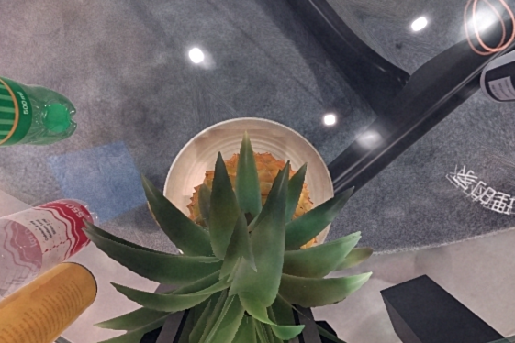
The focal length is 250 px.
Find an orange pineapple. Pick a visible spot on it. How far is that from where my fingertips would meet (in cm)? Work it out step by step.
Where the fingertips would meet: at (241, 337), depth ~ 8.7 cm
Orange pineapple: at (270, 207), depth ~ 5.9 cm
Forward = object depth - fingertip depth = 5.9 - 8.7 = -2.8 cm
Right of the fingertips ~ 0.8 cm
Down from the fingertips ~ -5.1 cm
Straight-line distance = sqrt(forward**2 + right**2 + down**2) = sqrt((-2.8)**2 + 0.8**2 + (-5.1)**2) = 5.9 cm
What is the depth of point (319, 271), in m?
0.08
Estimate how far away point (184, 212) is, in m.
0.30
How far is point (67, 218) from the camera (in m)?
0.25
